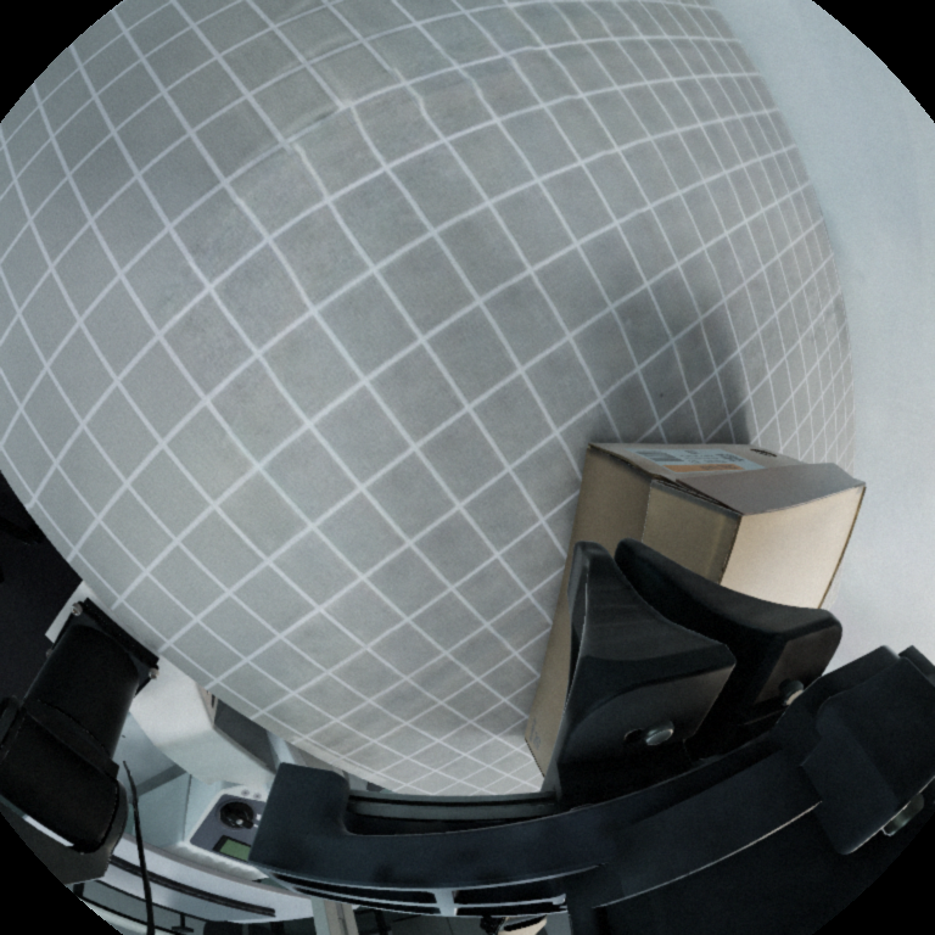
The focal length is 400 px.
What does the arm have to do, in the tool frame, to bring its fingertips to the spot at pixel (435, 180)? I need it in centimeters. Left 5.7 cm; up 16.0 cm; forward 12.3 cm
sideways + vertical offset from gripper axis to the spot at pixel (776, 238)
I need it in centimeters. Right 26.4 cm; up 19.5 cm
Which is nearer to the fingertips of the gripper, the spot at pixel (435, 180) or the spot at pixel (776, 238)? The spot at pixel (435, 180)
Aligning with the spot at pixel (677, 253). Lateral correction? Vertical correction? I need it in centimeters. Right 11.7 cm; up 14.0 cm
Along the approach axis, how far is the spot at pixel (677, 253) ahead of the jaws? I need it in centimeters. 17.2 cm
